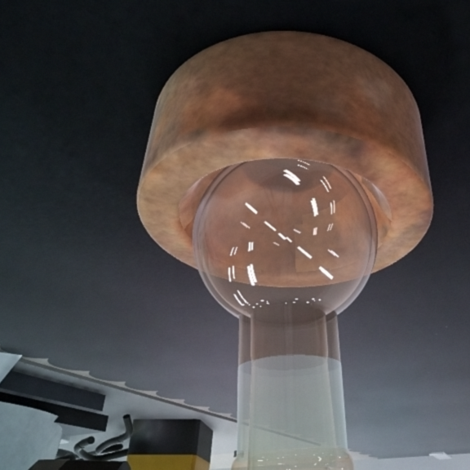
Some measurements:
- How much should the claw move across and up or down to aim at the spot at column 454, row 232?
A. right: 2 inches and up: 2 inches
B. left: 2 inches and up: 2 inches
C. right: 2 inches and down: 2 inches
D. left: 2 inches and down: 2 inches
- A
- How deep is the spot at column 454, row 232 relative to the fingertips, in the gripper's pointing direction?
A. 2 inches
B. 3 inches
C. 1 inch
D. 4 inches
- D
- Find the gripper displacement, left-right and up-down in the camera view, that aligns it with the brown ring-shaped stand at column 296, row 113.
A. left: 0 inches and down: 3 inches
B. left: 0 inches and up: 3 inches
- B
